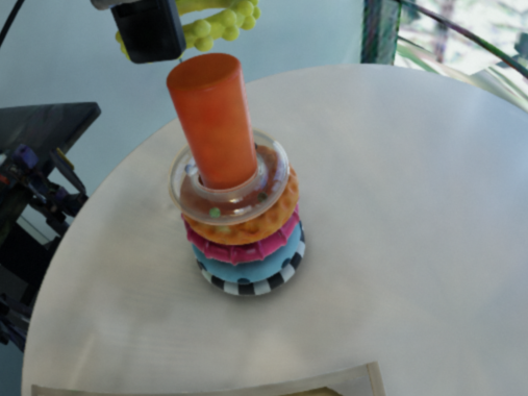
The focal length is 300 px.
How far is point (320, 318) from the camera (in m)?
0.246
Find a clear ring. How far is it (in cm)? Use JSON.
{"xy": [270, 159], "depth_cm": 18.6}
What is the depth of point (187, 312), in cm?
26.4
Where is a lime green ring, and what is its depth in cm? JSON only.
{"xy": [203, 34], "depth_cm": 9.6}
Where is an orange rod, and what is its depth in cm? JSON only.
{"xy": [202, 95], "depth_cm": 13.0}
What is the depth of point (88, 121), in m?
0.472
